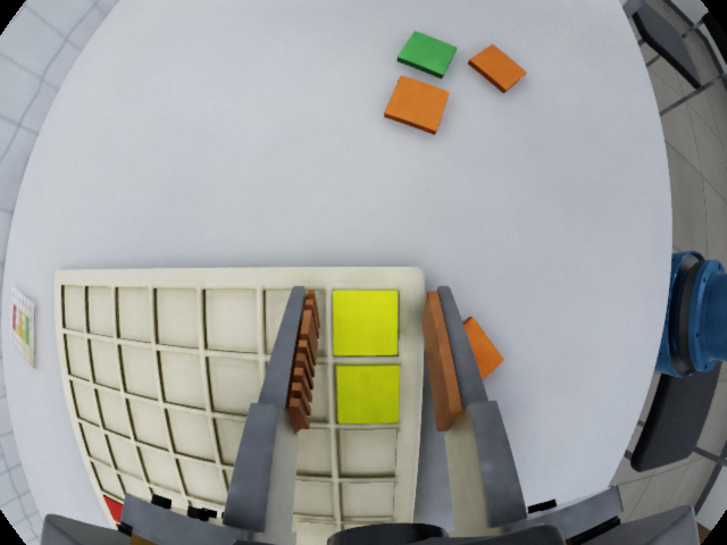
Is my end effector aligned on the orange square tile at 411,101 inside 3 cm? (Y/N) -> N
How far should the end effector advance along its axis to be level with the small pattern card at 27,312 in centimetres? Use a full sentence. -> In the pointing direction, the distance still to close between the jaws and the small pattern card at 27,312 is 0.5 cm.
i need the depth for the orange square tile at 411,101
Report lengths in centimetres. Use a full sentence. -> The depth of the orange square tile at 411,101 is 11.9 cm.
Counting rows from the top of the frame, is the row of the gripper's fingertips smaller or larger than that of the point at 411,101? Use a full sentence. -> The row number is larger for the gripper's fingertips.
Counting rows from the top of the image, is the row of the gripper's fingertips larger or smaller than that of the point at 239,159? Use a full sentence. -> The row number is larger for the gripper's fingertips.
